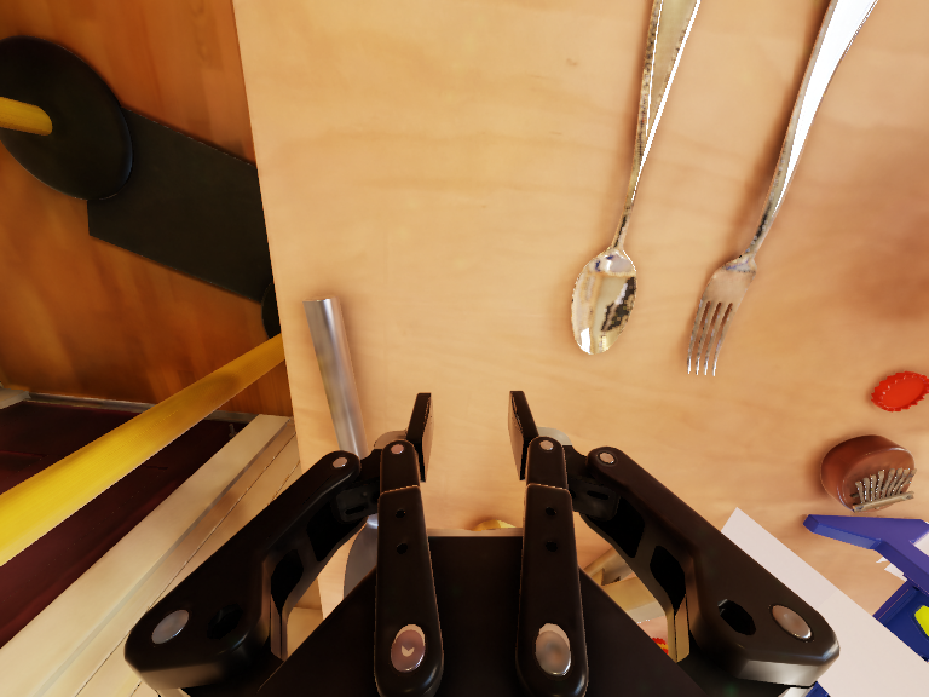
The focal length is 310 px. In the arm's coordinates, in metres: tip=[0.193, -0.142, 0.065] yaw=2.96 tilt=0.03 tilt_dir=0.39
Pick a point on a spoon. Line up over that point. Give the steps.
Spoon: at (593, 320)
Where the gripper would land: (471, 347)
Gap right in the image: about 0.082 m
Gap up in the image: about 0.024 m
Image right, in the arm's axes = (cos(yaw), sin(yaw)) = (cos(2.96), sin(2.96)) = (-0.984, 0.181)
Image up, in the arm's axes = (-sin(yaw), cos(yaw)) = (-0.181, -0.984)
Move = gap right * image right + gap up * image up = 0.082 * (-0.984, 0.181) + 0.024 * (-0.181, -0.984) = (-0.085, -0.009) m
New position = tip + move = (0.193, -0.142) + (-0.085, -0.009) = (0.108, -0.151) m
Length of the move = sqrt((-0.085)^2 + (-0.009)^2) = 0.085 m
Lined up before moving (within 0.02 m)? 0.085 >= 0.02, so no
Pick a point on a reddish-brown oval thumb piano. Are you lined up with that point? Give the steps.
Reddish-brown oval thumb piano: at (860, 464)
Where the gripper would land: (471, 347)
Gap right in the image: about 0.298 m
Gap up in the image: about -0.085 m
Image right, in the arm's axes = (cos(yaw), sin(yaw)) = (cos(2.96), sin(2.96)) = (-0.984, 0.181)
Image up, in the arm's axes = (-sin(yaw), cos(yaw)) = (-0.181, -0.984)
Move = gap right * image right + gap up * image up = 0.298 * (-0.984, 0.181) + (-0.085) * (-0.181, -0.984) = (-0.278, 0.138) m
New position = tip + move = (0.193, -0.142) + (-0.278, 0.138) = (-0.085, -0.004) m
Length of the move = sqrt((-0.278)^2 + 0.138^2) = 0.310 m
Lined up (within 0.02 m)? 0.310 >= 0.02, so no
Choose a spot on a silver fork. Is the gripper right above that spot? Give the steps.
Silver fork: at (830, 51)
Where the gripper would land: (471, 347)
Gap right in the image: about 0.174 m
Gap up in the image: about 0.163 m
Image right, in the arm's axes = (cos(yaw), sin(yaw)) = (cos(2.96), sin(2.96)) = (-0.984, 0.181)
Image up, in the arm's axes = (-sin(yaw), cos(yaw)) = (-0.181, -0.984)
Move = gap right * image right + gap up * image up = 0.174 * (-0.984, 0.181) + 0.163 * (-0.181, -0.984) = (-0.201, -0.129) m
New position = tip + move = (0.193, -0.142) + (-0.201, -0.129) = (-0.008, -0.271) m
Length of the move = sqrt((-0.201)^2 + (-0.129)^2) = 0.239 m
Lined up (within 0.02 m)? 0.239 >= 0.02, so no
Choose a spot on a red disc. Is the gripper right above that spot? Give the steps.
Red disc: at (915, 387)
Where the gripper would land: (471, 347)
Gap right in the image: about 0.321 m
Gap up in the image: about -0.024 m
Image right, in the arm's axes = (cos(yaw), sin(yaw)) = (cos(2.96), sin(2.96)) = (-0.984, 0.181)
Image up, in the arm's axes = (-sin(yaw), cos(yaw)) = (-0.181, -0.984)
Move = gap right * image right + gap up * image up = 0.321 * (-0.984, 0.181) + (-0.024) * (-0.181, -0.984) = (-0.312, 0.082) m
New position = tip + move = (0.193, -0.142) + (-0.312, 0.082) = (-0.119, -0.060) m
Length of the move = sqrt((-0.312)^2 + 0.082^2) = 0.323 m
Lined up (within 0.02 m)? 0.323 >= 0.02, so no
